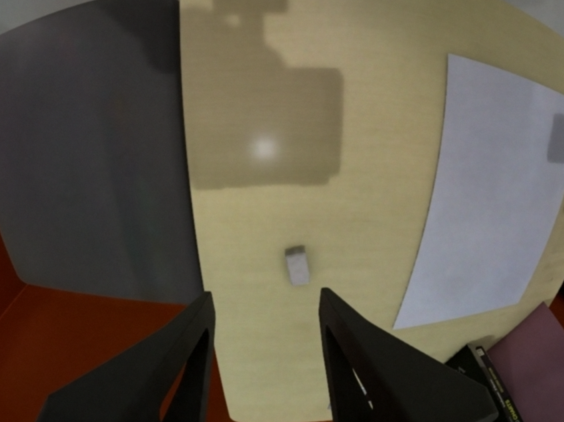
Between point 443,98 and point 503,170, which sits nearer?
point 443,98

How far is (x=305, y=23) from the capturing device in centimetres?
16.4

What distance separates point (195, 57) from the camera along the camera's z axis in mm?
169

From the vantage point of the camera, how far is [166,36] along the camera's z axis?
0.391 m

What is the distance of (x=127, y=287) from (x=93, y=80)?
46.3 centimetres

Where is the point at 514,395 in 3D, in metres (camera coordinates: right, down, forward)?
(0.352, 0.261, 0.265)

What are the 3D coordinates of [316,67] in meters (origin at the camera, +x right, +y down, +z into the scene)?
(0.024, -0.097, 0.178)

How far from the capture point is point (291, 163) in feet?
0.678

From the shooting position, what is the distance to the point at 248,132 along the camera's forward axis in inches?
7.66

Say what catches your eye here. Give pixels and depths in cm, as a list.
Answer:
- small eraser [298,260]: 23.0 cm

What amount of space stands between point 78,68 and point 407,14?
0.520 metres

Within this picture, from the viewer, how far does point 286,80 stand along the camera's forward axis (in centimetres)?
18.1

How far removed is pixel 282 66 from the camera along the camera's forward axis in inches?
6.96

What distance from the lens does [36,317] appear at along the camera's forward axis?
0.531 m

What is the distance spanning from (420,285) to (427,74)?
0.652ft

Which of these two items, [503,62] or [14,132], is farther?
[14,132]

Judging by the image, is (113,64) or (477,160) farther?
(113,64)

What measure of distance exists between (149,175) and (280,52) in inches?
15.73
